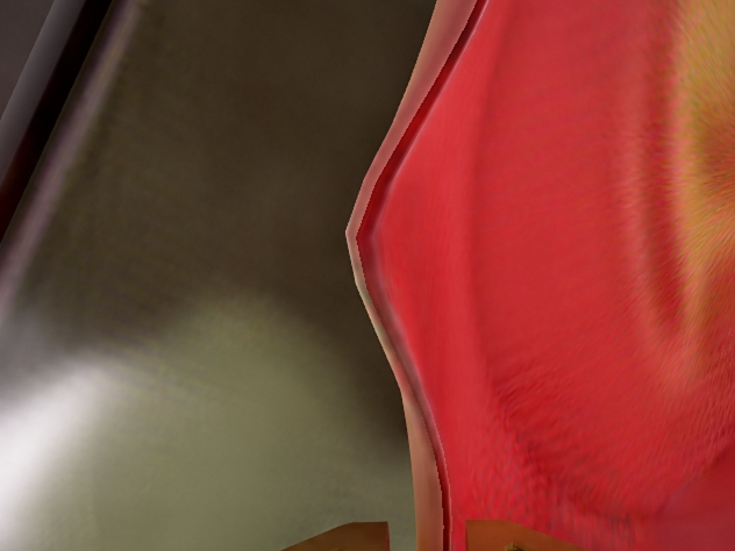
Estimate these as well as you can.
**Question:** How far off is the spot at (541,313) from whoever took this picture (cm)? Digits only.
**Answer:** 12.6

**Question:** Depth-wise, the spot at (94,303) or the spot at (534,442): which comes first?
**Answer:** spot at (94,303)

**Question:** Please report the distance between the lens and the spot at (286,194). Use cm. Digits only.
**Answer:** 12.1

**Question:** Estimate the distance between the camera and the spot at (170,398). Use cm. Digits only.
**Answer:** 12.2

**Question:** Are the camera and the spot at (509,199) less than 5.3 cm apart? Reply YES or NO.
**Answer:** NO

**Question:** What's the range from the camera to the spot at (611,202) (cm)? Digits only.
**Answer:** 12.7

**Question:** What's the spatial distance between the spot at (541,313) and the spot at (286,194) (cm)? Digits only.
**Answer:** 4.0

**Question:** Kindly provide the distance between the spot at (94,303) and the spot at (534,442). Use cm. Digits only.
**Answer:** 6.8

